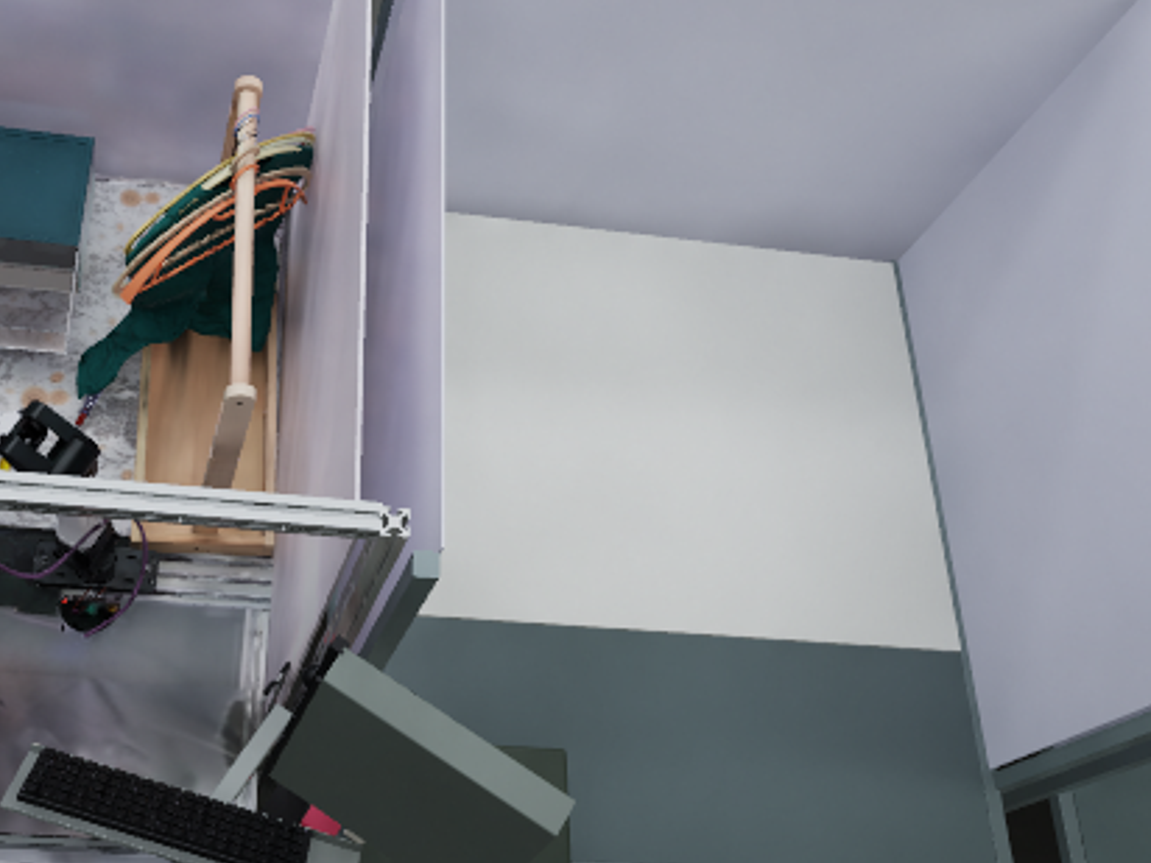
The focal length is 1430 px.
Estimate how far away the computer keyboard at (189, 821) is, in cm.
181.7
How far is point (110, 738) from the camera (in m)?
2.256
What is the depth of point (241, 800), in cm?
225.1
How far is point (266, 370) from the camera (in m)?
2.558
